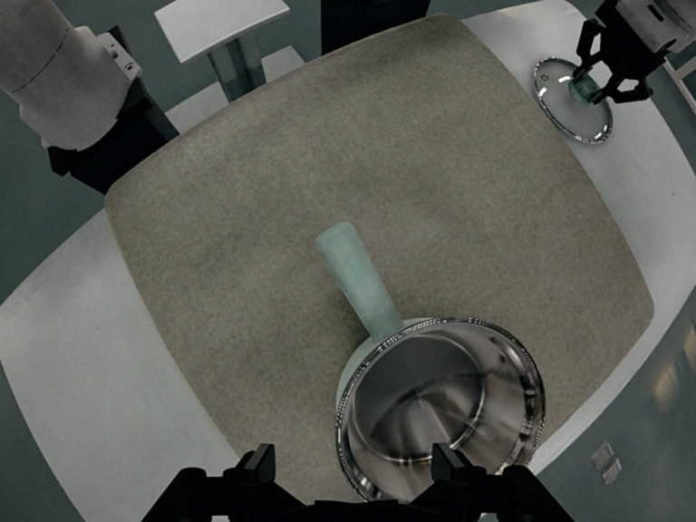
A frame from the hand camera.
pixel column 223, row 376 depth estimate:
12.0 in
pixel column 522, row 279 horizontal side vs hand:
right
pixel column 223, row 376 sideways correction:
4.8 in to the left
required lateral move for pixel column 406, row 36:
right
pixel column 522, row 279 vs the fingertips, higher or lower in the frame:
higher
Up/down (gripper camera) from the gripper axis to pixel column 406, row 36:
up
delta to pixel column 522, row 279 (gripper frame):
7.1 in to the right, then 4.4 in up, then 5.8 in forward
